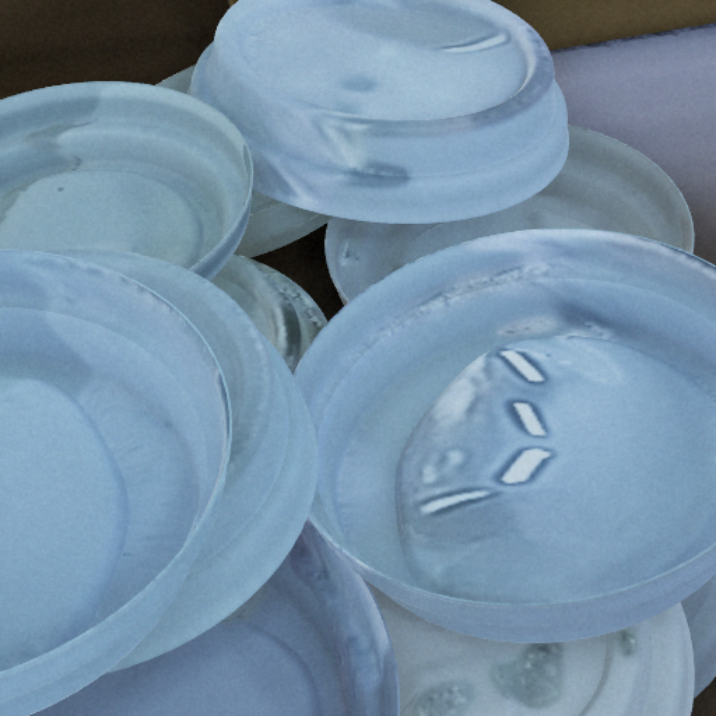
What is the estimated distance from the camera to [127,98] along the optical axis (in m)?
0.40

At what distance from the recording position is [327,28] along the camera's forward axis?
418mm

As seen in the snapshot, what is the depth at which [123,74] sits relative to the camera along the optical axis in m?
0.48

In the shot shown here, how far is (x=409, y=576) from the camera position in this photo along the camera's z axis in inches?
12.30

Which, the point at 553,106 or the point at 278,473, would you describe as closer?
the point at 278,473

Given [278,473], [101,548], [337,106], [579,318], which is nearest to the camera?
[101,548]

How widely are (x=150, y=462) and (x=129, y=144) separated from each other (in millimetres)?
135

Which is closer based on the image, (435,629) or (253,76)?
(435,629)

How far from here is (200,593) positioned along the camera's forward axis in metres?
0.28

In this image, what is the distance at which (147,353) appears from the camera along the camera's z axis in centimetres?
28.7

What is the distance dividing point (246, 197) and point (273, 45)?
2.28 inches

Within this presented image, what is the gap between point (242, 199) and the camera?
14.86 inches

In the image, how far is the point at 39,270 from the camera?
294 mm

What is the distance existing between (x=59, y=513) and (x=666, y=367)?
121 mm

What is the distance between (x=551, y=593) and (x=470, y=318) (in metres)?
0.07

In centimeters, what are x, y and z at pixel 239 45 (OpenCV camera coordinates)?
(-2.6, -7.0, 40.3)

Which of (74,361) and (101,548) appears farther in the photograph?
(74,361)

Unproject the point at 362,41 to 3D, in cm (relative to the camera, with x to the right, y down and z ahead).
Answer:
(0.1, -7.3, 41.4)

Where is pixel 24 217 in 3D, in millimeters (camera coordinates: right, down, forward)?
(-72, -30, 388)

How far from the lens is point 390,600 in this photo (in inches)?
12.62

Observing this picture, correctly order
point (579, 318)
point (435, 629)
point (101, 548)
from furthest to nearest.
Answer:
point (579, 318)
point (435, 629)
point (101, 548)

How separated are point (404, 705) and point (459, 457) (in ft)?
0.15

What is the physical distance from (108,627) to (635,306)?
0.14m
